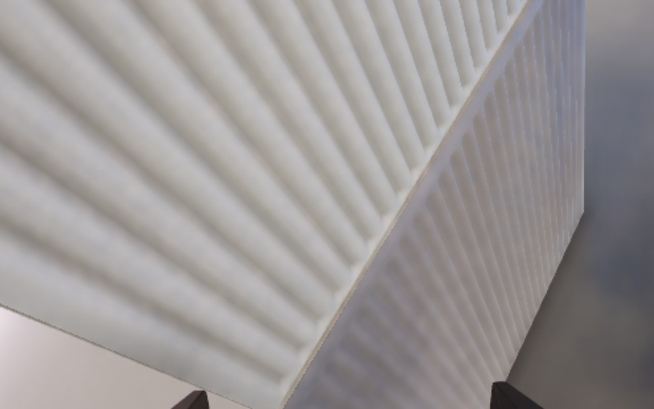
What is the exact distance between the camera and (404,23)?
79 mm

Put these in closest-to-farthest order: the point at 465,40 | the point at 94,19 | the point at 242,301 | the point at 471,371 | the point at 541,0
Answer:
the point at 94,19 → the point at 242,301 → the point at 465,40 → the point at 541,0 → the point at 471,371

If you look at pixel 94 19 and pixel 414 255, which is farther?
pixel 414 255

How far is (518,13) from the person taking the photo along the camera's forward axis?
4.28 inches

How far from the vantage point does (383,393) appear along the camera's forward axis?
0.110 metres

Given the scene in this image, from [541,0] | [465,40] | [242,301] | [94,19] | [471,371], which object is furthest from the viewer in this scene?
[471,371]

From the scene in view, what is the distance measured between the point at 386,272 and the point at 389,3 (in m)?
0.052

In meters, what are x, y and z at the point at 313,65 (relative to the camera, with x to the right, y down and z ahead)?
(-0.002, -0.019, 0.064)

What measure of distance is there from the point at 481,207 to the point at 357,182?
2.45 inches

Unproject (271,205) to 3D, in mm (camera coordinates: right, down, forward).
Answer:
(-8, 0, 65)

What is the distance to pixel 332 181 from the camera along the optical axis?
0.246ft

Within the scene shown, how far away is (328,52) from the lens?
6.7 centimetres

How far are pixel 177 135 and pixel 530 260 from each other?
0.540 feet

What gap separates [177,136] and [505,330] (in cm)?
16.4

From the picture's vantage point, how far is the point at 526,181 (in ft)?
0.491

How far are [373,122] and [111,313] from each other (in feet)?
0.161

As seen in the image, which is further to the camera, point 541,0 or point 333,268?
point 541,0

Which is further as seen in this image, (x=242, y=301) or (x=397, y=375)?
(x=397, y=375)

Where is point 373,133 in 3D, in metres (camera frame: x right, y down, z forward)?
(0.008, -0.012, 0.080)

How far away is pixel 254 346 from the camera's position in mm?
70

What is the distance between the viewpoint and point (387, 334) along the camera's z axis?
104 millimetres

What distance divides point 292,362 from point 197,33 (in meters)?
0.054

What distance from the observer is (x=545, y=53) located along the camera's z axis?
133mm
